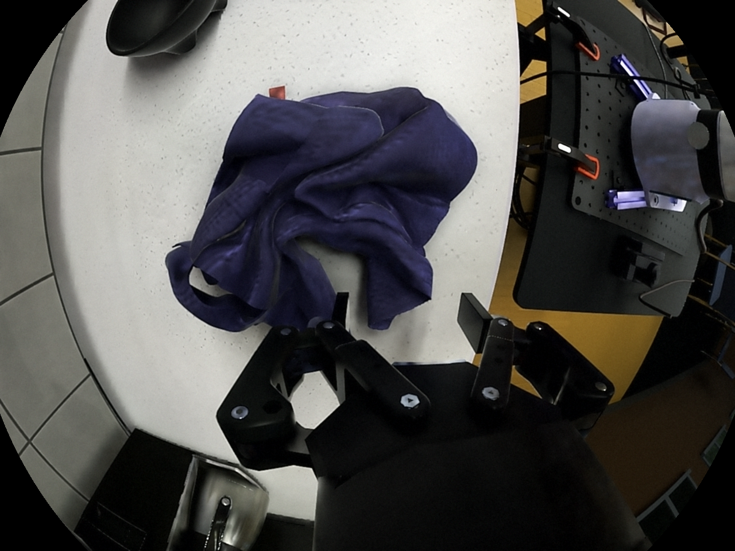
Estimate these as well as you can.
depth of pixel column 559, row 335
A. 1.6 in B. 2.6 in C. 6.4 in D. 4.1 in
D.
So how far is the purple cloth at pixel column 364, row 170 from pixel column 499, row 349?
A. 10.8 in B. 6.9 in C. 4.4 in D. 2.8 in
C.
Depth-wise, which is further back, the purple cloth at pixel column 364, row 170 or pixel column 424, row 326?
A. pixel column 424, row 326 B. the purple cloth at pixel column 364, row 170
A.
Measure pixel column 424, row 326 to pixel column 559, row 335, straight line.
A. 3.1 in B. 1.6 in C. 6.0 in D. 11.7 in
C.
